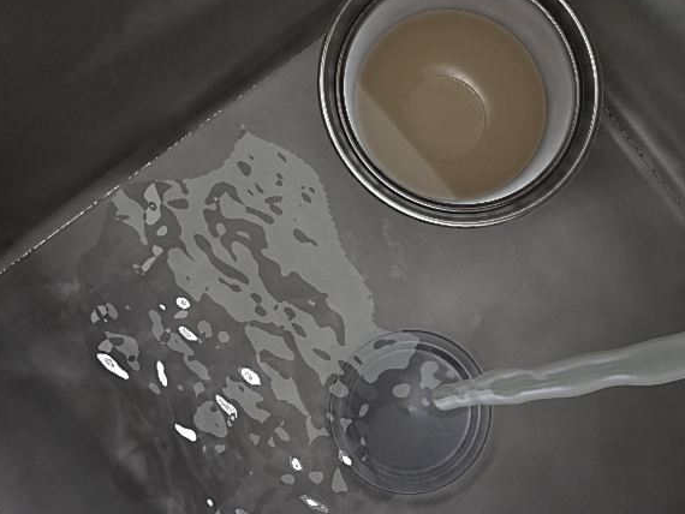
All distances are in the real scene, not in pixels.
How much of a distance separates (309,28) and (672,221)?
27.9cm

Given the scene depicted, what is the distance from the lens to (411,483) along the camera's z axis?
591mm

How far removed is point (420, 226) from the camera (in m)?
0.607

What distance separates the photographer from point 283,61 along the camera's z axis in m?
0.608

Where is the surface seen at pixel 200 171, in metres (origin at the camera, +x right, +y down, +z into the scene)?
(-0.092, -0.056, 0.601)

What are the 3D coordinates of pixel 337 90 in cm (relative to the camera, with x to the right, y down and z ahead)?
(-0.3, -9.6, 52.8)

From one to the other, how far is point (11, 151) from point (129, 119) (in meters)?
0.087

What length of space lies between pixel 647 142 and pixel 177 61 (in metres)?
0.316

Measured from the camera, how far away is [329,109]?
1.706 feet

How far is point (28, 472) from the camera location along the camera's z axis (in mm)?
578

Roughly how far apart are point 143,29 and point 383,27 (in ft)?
0.544

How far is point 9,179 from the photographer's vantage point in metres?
0.508

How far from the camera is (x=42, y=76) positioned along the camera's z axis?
1.414 ft

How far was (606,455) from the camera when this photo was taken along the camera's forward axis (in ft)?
1.953

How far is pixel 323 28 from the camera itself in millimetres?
611

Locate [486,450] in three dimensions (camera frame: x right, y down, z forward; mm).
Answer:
(96, 129, 595)

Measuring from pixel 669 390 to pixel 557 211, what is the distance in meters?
0.144
